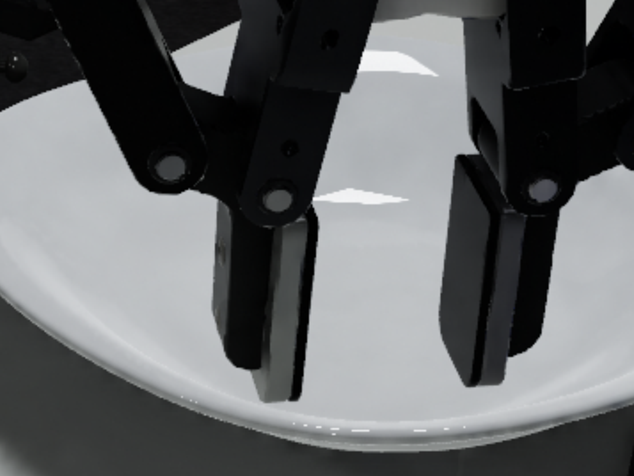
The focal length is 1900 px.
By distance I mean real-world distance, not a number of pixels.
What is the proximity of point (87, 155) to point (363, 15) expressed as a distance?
264 millimetres

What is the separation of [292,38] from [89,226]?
0.802 feet

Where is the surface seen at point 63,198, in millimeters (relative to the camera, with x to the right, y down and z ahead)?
(-70, -11, 524)

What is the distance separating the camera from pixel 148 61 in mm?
289

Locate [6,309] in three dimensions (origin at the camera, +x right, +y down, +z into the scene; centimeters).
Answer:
(-8.4, 1.9, 51.1)

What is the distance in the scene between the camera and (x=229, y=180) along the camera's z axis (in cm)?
30.8

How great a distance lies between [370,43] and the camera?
23.54 inches

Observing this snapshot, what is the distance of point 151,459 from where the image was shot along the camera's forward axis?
453 mm

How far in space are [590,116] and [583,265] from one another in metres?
0.222

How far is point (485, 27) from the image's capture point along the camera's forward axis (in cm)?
30.8

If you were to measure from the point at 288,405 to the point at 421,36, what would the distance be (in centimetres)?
26.7

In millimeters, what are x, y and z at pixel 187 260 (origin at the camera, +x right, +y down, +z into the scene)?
(-36, 6, 533)

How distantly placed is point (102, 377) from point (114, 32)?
0.693 ft

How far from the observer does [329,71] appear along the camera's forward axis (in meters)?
0.291

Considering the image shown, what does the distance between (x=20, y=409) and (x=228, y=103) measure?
177 millimetres

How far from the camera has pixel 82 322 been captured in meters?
0.441

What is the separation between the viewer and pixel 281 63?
0.289 m

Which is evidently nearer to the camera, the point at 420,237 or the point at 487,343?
the point at 487,343

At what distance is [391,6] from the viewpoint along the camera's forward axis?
294 mm
